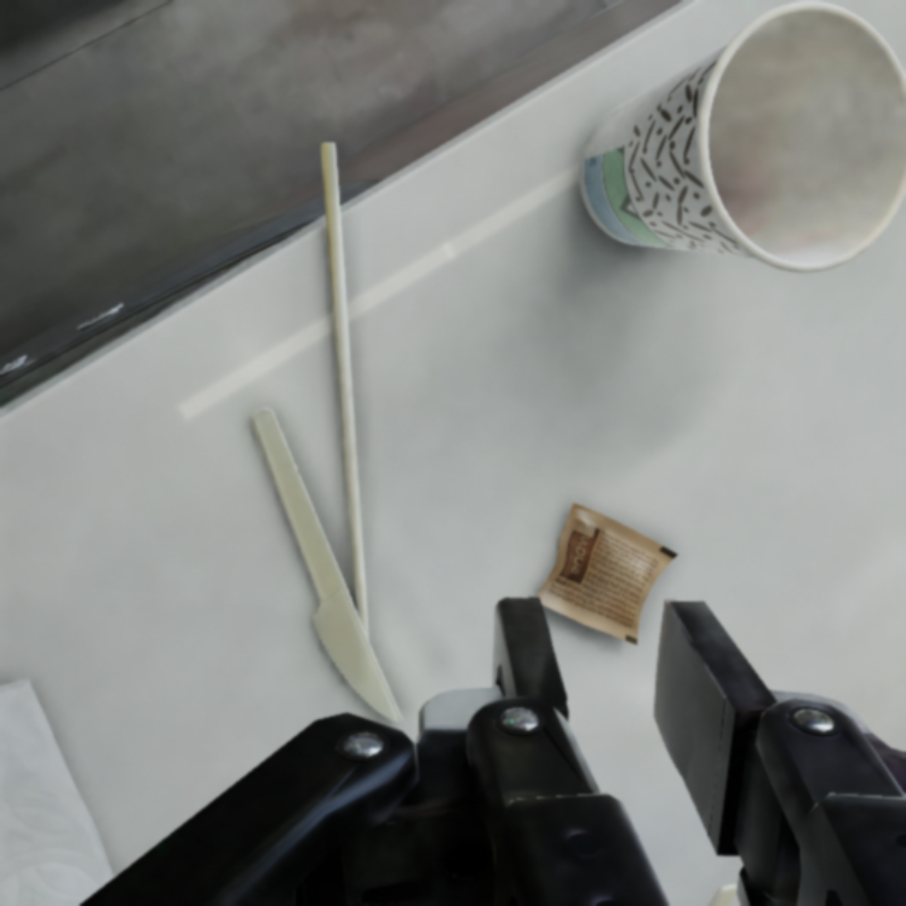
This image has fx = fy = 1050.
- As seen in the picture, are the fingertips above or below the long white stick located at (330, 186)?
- below
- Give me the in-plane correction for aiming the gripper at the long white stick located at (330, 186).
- left 0.058m, up 0.071m
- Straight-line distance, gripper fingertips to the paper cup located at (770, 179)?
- about 0.316m
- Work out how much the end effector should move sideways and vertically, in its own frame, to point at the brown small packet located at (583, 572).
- right 0.049m, down 0.098m
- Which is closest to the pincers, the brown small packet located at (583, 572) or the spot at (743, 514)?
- the brown small packet located at (583, 572)
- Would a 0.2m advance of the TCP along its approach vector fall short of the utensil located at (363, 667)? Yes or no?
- yes
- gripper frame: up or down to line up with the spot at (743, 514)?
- down
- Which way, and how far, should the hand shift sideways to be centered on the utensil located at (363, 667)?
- left 0.049m
